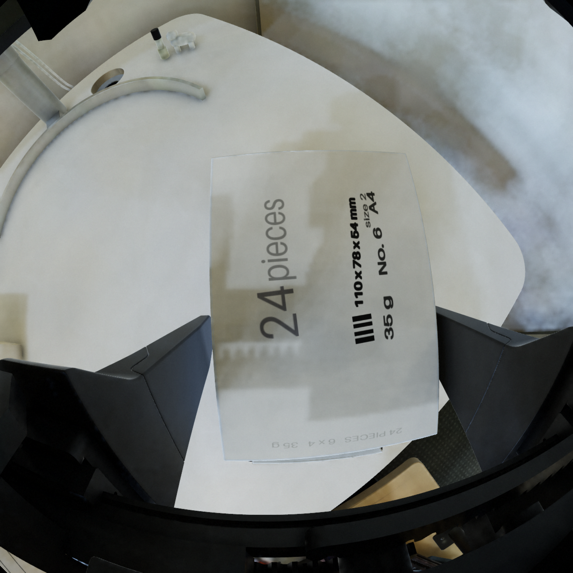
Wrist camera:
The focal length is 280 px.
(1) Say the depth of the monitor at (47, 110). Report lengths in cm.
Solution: Its depth is about 24.8 cm.
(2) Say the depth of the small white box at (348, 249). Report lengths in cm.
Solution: Its depth is about 8.9 cm.
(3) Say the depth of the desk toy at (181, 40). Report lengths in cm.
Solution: Its depth is about 27.6 cm.
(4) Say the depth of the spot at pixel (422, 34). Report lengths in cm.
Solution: Its depth is about 27.0 cm.
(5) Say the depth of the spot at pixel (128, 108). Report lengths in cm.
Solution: Its depth is about 28.3 cm.
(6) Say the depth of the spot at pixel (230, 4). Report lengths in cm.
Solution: Its depth is about 38.0 cm.
